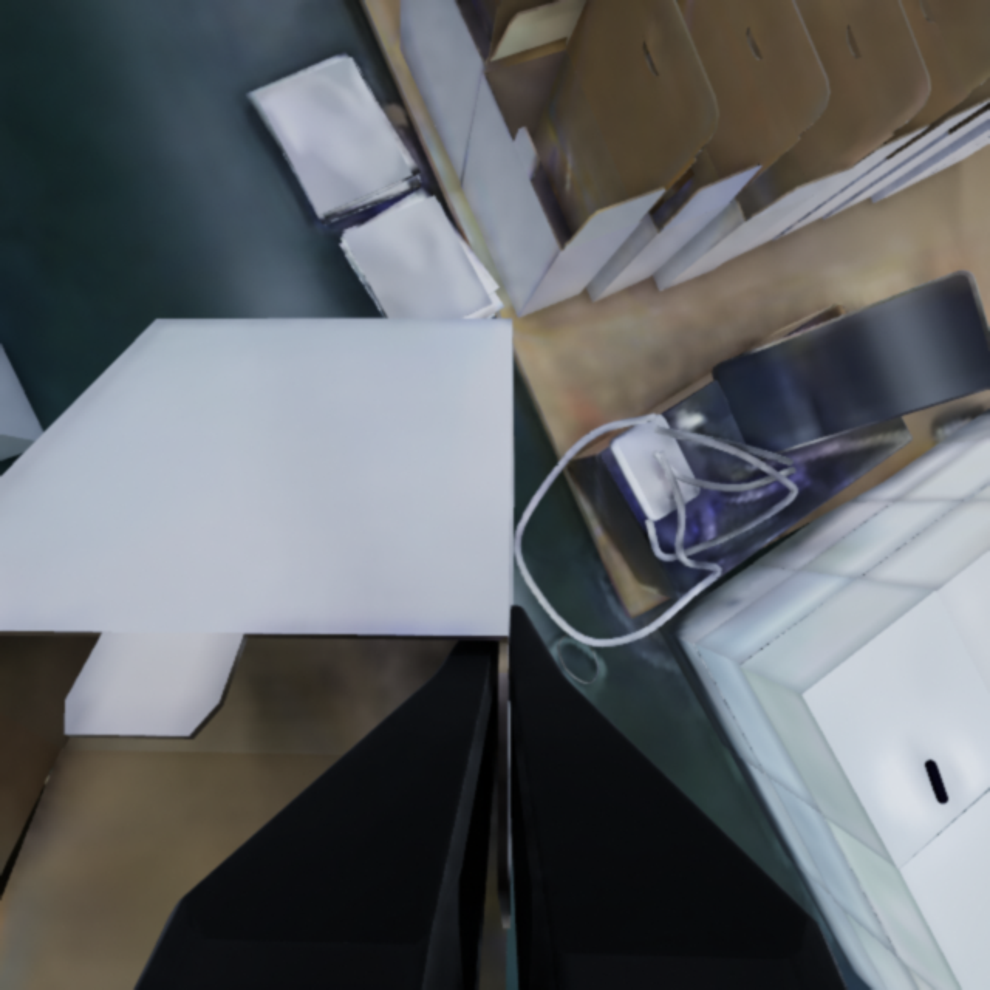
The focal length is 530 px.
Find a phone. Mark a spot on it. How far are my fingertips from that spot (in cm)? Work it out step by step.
Where the fingertips would meet: pixel (502, 628), depth ≈ 11.2 cm
Phone: pixel (911, 344), depth ≈ 31.4 cm
Ahead = object depth − fingertip depth = 31.4 − 11.2 = 20.2 cm
Right of the fingertips ≈ 24.7 cm
Down from the fingertips ≈ -11.8 cm
Total distance = √(ahead² + right² + down²) = √(20.2² + 24.7² + (-11.8)²) = 34.0 cm
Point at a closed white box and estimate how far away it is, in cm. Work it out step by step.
Pixel: (856, 751)
Edge pixels: (796, 769), (975, 669)
Size in pixels = √((975 − 796)² + (769 − 669)²) = 205 px
True size ≈ 11.2 cm
Depth = focal length × true size / size in pixels = 530 × 11.2 / 205 = 29.0 cm
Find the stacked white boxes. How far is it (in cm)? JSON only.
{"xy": [933, 500], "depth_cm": 37.7}
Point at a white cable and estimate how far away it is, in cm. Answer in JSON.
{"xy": [689, 436], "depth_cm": 31.8}
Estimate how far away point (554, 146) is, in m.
0.345
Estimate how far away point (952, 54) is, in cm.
28.0
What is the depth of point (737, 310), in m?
0.427
